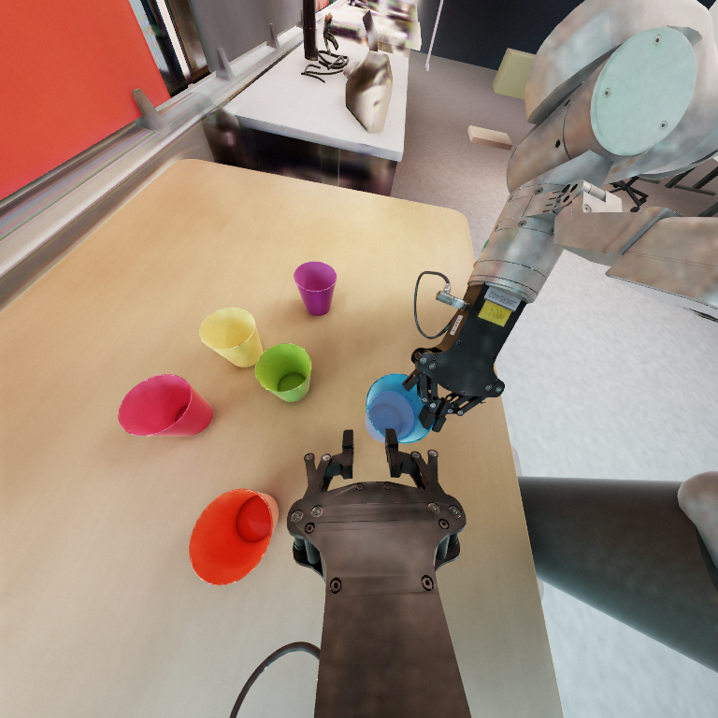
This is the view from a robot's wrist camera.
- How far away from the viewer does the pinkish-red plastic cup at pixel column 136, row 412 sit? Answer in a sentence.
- The distance between the lens and the pinkish-red plastic cup at pixel column 136, row 412 is 10.5 in.
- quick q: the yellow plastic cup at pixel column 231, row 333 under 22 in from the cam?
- yep
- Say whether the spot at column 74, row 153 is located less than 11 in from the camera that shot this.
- nope
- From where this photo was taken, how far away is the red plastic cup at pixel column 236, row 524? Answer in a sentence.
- In this image, the depth of the red plastic cup at pixel column 236, row 524 is roughly 10.8 in.
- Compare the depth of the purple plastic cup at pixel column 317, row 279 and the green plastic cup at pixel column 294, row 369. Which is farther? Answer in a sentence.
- Depth comparison of the purple plastic cup at pixel column 317, row 279 and the green plastic cup at pixel column 294, row 369: the farther is the purple plastic cup.
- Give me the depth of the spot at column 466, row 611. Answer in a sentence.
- The camera is separated from the spot at column 466, row 611 by 10.4 in.
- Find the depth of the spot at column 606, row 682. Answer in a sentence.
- The z-distance from the camera to the spot at column 606, row 682 is 29.8 in.
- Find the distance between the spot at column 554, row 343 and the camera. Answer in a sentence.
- The picture puts the spot at column 554, row 343 at a depth of 57.1 in.
